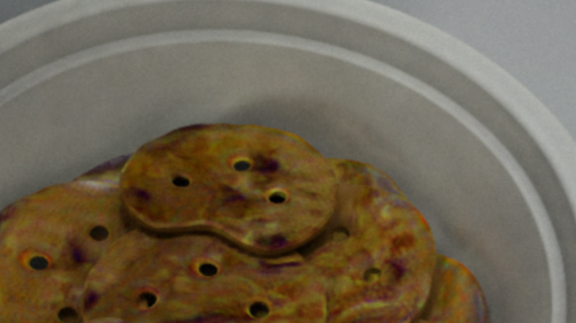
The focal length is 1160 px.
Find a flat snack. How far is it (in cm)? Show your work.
Position in the image: (246, 193)
Opposite edges: (128, 160), (336, 207)
Apparent size = sqrt((336 - 128)^2 + (207 - 160)^2) = 213 px
Real size ≈ 4.9 cm
Depth = focal length * real size / apparent size = 1160 * 4.9 / 213 = 26.7 cm
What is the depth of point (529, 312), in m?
0.235
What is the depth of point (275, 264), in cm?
25.0
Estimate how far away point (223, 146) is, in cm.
27.3
